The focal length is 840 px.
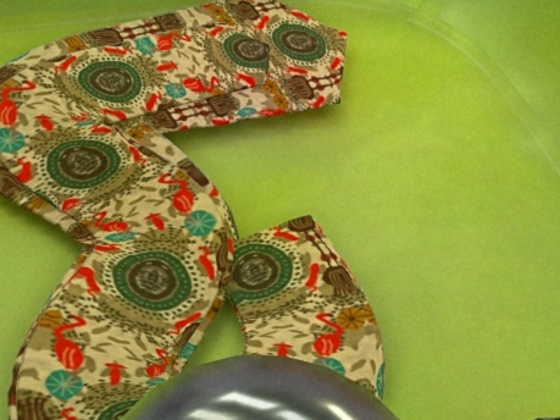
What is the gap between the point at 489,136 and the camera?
0.356 meters

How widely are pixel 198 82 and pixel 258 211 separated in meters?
0.064

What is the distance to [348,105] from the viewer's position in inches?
14.03

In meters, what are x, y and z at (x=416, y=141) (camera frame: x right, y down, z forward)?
(0.056, -0.028, 0.347)

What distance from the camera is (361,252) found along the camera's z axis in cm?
30.3

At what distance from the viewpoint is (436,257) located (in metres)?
0.307

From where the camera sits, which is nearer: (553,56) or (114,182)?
(114,182)

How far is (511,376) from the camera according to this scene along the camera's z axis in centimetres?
27.7

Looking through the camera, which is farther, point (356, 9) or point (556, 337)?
point (356, 9)

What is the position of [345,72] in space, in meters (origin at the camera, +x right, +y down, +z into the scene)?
(0.029, -0.060, 0.371)

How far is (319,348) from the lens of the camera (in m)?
0.263

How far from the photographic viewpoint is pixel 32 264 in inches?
10.96

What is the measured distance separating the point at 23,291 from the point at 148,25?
5.53 inches

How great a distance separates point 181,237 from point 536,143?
0.162 m

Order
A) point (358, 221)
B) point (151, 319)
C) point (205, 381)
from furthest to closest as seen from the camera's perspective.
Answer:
1. point (358, 221)
2. point (151, 319)
3. point (205, 381)

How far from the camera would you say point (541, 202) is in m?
0.334
